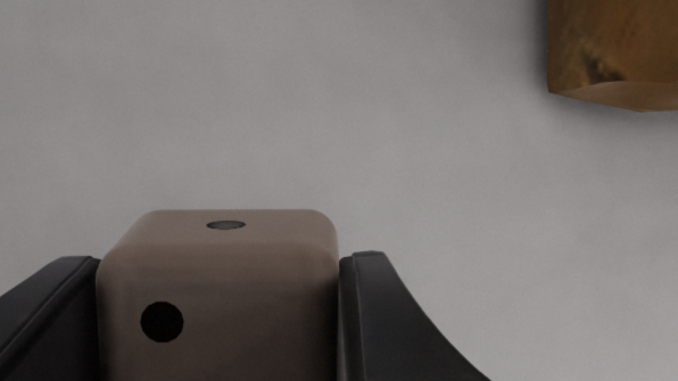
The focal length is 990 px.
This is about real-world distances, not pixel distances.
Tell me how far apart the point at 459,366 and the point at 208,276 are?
1.46 inches

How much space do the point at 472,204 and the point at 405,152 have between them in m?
0.023

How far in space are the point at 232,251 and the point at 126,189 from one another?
0.420 feet

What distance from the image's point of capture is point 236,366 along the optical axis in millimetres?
119

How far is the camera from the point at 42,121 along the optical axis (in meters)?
0.235

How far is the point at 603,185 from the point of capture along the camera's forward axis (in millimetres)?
272

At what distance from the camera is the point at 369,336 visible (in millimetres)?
100

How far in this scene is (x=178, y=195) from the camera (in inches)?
9.58

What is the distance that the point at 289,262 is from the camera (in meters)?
0.118

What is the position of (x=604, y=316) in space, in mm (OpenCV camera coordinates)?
(74, 35, 273)

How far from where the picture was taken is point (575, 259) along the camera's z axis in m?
0.270

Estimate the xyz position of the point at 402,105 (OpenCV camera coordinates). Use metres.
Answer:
(0.016, -0.022, 0.257)

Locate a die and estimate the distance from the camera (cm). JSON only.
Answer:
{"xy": [178, 364], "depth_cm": 11.9}

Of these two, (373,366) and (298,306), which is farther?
(298,306)

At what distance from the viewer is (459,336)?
0.262m

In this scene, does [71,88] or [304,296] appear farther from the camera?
[71,88]

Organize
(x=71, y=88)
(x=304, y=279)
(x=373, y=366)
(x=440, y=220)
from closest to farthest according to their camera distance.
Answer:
(x=373, y=366), (x=304, y=279), (x=71, y=88), (x=440, y=220)

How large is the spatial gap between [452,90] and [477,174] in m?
0.023
